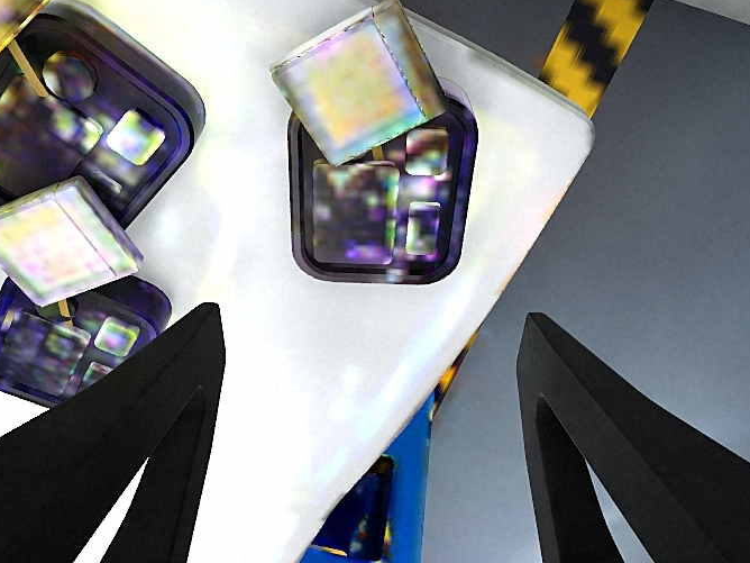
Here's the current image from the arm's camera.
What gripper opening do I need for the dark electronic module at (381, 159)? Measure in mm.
40
